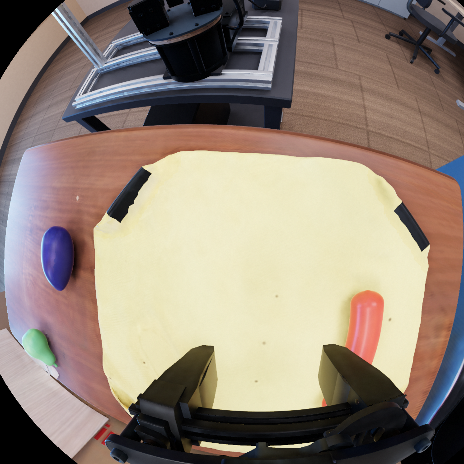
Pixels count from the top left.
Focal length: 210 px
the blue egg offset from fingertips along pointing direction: 28 millimeters
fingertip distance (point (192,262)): 89 millimeters
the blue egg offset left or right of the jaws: left by 185 millimeters
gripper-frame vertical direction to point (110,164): up
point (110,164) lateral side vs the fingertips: left
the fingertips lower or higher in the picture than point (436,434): higher
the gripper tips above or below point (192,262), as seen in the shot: below
